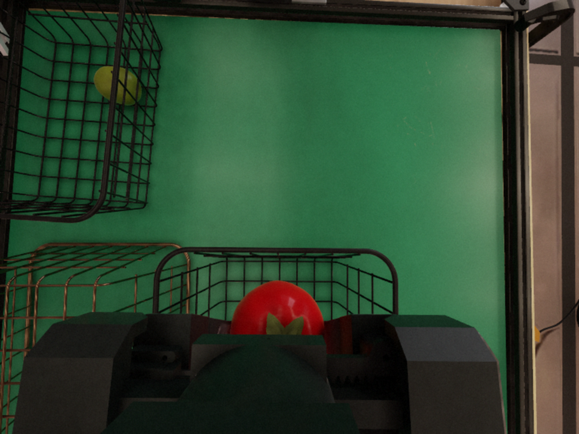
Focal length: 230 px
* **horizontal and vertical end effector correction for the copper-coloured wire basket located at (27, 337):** Left: 0.350 metres, down: 0.058 metres.
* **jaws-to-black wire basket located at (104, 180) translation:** Left: 0.159 metres, up: 0.123 metres, forward: 0.008 metres.
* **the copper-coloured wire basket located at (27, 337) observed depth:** 0.314 metres.
